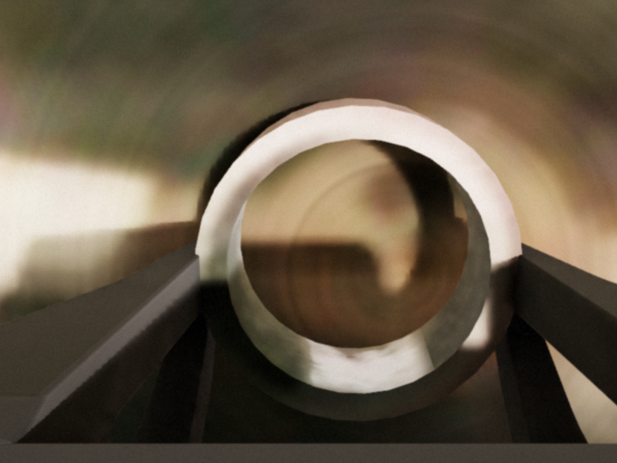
Question: From where this photo was taken, how far away is the small ring at pixel column 426, row 364?
Answer: 12.6 cm.

Question: What is the depth separation between point column 206, row 347 and point column 70, row 199, the farther of the two?
Answer: 2.6 cm.

Question: I need to know: is point column 337, row 355 over 20 cm from the camera?
Answer: No.

Question: What is the distance between the camera and point column 326, row 368?
Answer: 13.2 cm.

Question: Find the depth of point column 520, row 11.
Answer: 14.5 cm.

Question: checking depth order, point column 418, row 166 or point column 55, row 410 nearer the camera?
Answer: Point column 55, row 410.

